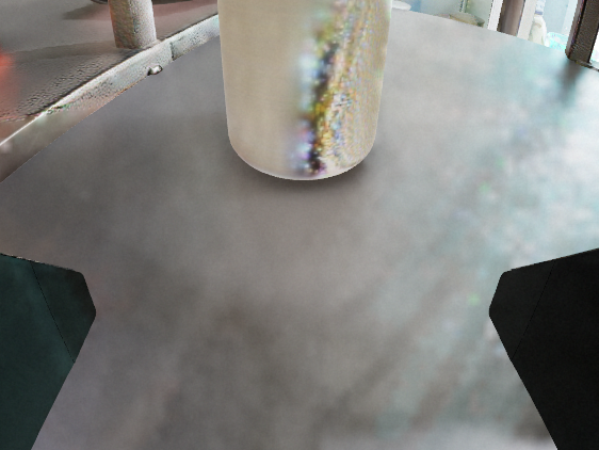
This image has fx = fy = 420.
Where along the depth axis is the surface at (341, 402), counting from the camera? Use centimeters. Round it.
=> It's roughly 11 cm from the lens.
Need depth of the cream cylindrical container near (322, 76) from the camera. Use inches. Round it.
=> The cream cylindrical container near (322, 76) sits about 6 in away.
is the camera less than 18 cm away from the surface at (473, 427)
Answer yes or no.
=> yes
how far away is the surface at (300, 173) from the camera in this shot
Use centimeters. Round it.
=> Somewhere near 17 cm.
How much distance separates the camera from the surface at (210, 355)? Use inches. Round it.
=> Its depth is about 5 in.
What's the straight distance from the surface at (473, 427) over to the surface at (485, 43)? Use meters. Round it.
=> 0.36 m or so.
